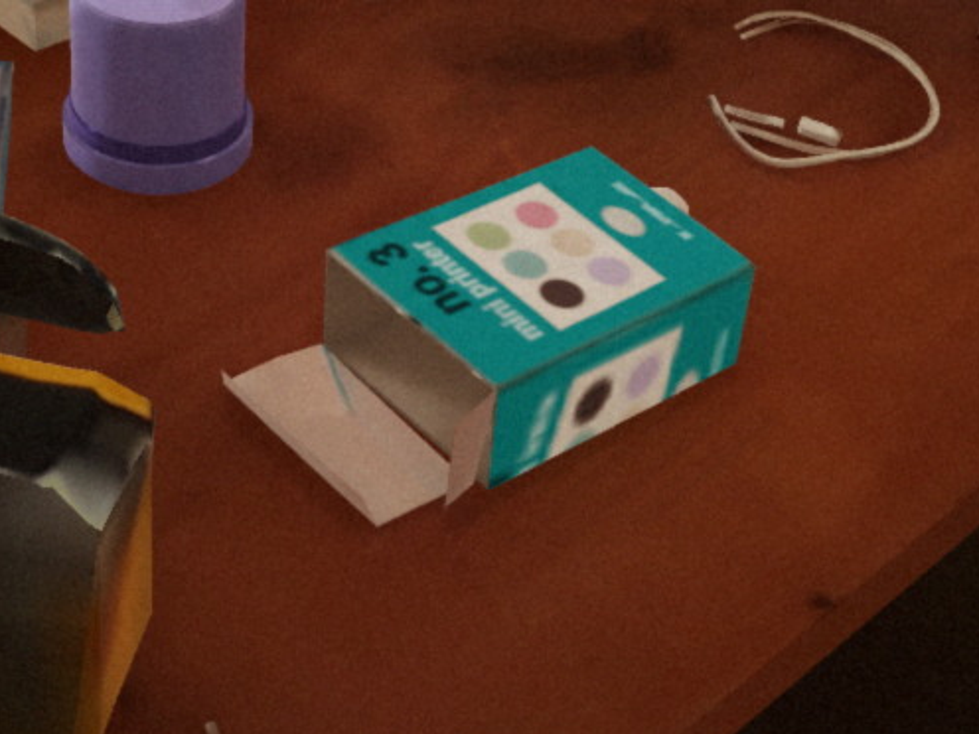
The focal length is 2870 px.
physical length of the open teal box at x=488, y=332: 17.6 centimetres.
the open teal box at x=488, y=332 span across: 10.7 centimetres.
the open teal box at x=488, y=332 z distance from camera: 101.1 centimetres.
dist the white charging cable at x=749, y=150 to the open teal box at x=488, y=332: 21.9 centimetres.
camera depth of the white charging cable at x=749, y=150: 118.9 centimetres.
